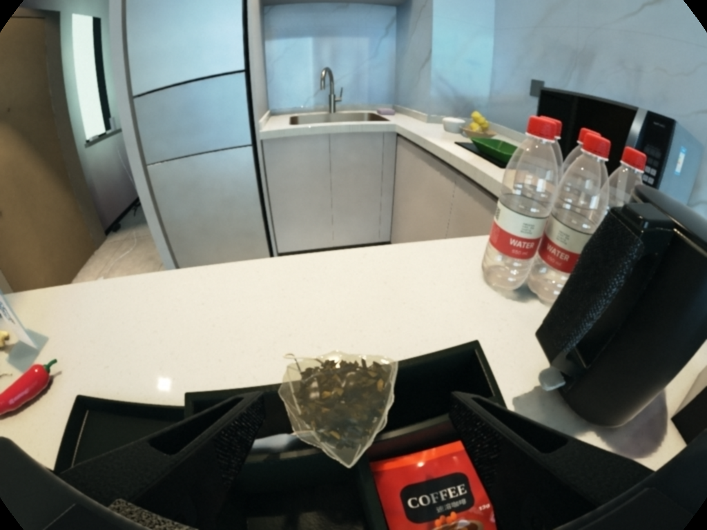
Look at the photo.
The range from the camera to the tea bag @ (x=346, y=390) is 0.09 m.
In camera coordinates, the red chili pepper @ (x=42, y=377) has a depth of 0.17 m.
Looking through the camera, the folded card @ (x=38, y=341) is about 0.22 m away.
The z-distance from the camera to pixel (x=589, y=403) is 0.17 m.
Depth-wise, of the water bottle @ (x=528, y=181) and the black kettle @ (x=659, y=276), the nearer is the black kettle.
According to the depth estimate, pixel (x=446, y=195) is 0.98 m from the camera.
